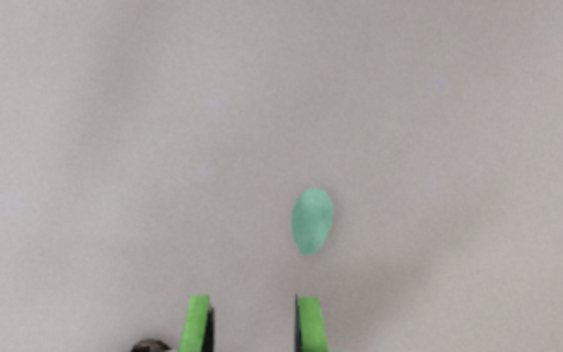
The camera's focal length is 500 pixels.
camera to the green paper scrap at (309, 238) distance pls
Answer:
It's 0.206 metres away.
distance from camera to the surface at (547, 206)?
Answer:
About 0.205 metres.
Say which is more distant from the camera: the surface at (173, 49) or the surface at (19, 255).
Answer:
I think the surface at (19, 255).
